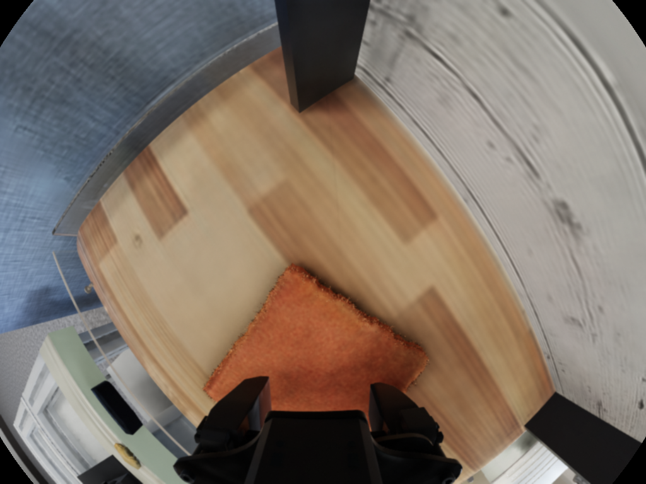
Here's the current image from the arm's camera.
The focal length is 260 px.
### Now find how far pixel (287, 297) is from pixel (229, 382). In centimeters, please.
6.7 cm

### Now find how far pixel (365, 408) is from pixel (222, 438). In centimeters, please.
9.0 cm

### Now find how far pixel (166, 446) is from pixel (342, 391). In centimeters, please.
46.8 cm

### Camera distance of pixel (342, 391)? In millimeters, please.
Its depth is about 132 mm.

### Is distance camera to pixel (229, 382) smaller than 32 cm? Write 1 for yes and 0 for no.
1

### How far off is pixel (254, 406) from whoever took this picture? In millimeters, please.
93 mm, roughly.

